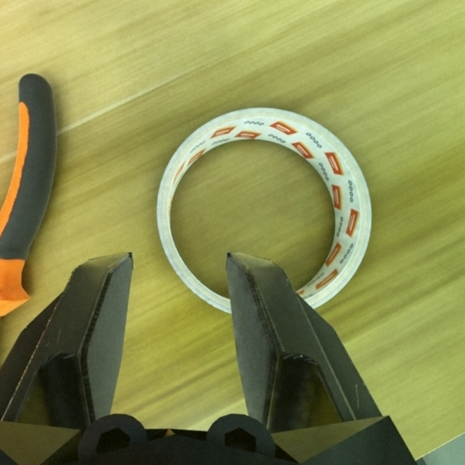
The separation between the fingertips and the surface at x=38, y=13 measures 14 centimetres.
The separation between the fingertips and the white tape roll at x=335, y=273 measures 6 centimetres.
